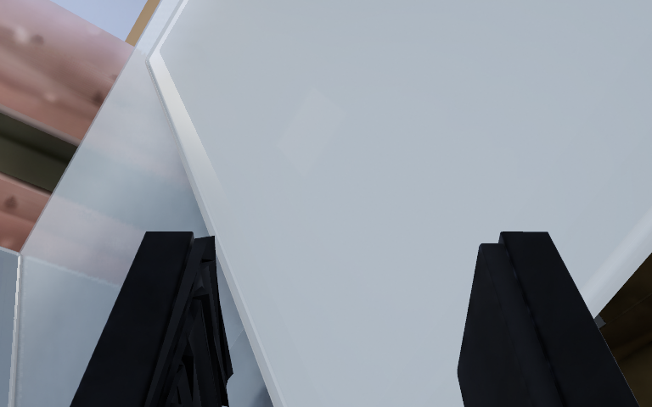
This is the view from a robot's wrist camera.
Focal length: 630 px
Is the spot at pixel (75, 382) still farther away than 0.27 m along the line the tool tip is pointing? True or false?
False.
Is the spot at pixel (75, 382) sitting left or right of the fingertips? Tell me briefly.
To line up with the spot at pixel (75, 382), the gripper must shift left.
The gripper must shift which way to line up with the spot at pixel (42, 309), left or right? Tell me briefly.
For alignment with the spot at pixel (42, 309), the direction of travel is left.
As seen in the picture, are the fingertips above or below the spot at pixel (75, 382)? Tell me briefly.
The fingertips appear above the spot at pixel (75, 382) in the picture.
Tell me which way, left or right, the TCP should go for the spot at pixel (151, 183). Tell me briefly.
With respect to the fingers, the spot at pixel (151, 183) is located on the left.
